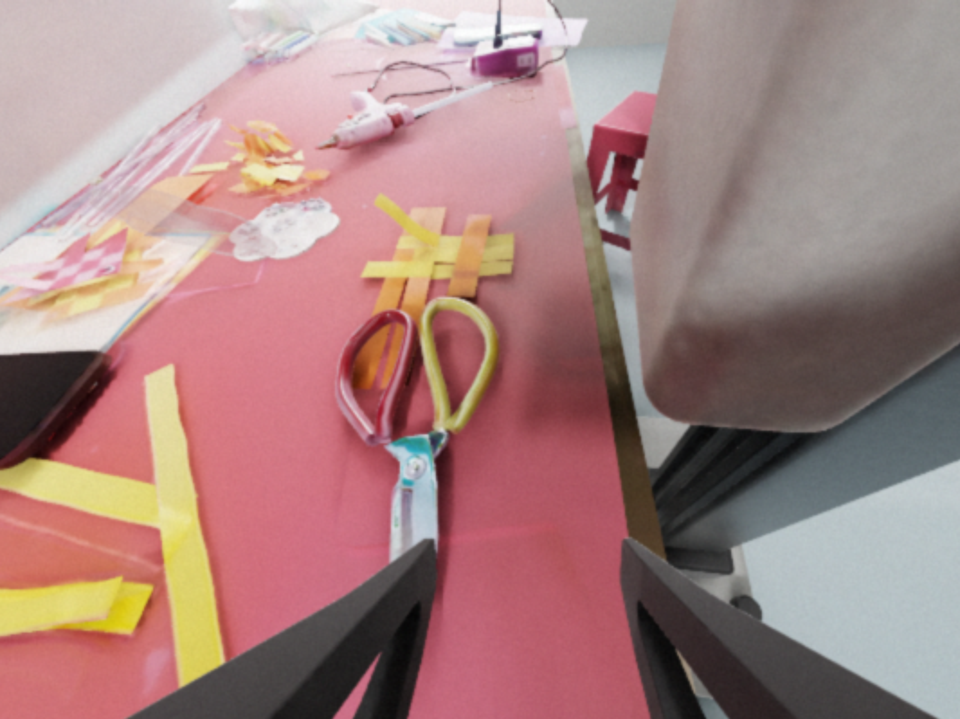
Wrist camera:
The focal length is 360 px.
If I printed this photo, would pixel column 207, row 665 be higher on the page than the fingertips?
No.
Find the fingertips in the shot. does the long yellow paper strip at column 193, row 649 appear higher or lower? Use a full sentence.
In the shot, the long yellow paper strip at column 193, row 649 appears lower than the fingertips.
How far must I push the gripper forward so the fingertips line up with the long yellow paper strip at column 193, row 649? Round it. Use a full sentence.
The forward distance from the fingertips along the gripper's axis to the long yellow paper strip at column 193, row 649 is 2 inches.
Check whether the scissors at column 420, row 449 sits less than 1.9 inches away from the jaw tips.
no
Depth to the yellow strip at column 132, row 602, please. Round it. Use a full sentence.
In camera coordinates, the yellow strip at column 132, row 602 has a depth of 7 inches.
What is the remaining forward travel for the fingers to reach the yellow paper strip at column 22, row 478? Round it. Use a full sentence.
The gripper's remaining advance to be level with the yellow paper strip at column 22, row 478 is 4 inches.
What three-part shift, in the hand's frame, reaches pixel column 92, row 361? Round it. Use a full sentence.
Your fingertips get to pixel column 92, row 361 if you move the hand 12 inches left, 1 inch up and 6 inches forward.
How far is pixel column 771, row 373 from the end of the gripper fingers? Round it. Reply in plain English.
Straight-line range from the fingertips to pixel column 771, row 373: 4 inches.
